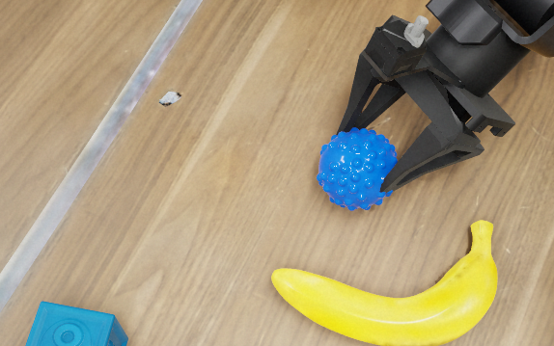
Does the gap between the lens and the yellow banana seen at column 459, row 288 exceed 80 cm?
Nope.
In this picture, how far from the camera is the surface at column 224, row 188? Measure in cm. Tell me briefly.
Estimated at 66.0 cm.
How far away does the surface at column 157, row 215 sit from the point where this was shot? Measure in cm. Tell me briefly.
Close to 64.9 cm.
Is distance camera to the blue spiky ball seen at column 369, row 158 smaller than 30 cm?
Nope.
